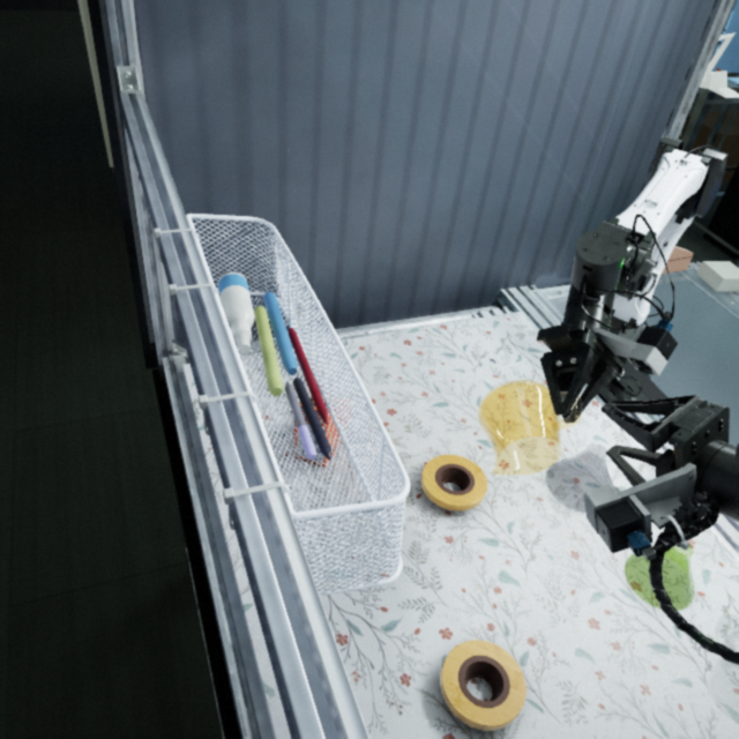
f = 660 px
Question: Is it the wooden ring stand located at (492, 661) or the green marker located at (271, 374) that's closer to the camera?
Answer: The green marker.

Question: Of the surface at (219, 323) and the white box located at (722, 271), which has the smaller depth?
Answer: The surface at (219, 323).

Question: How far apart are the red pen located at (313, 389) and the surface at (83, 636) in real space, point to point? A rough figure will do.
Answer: 50 in.

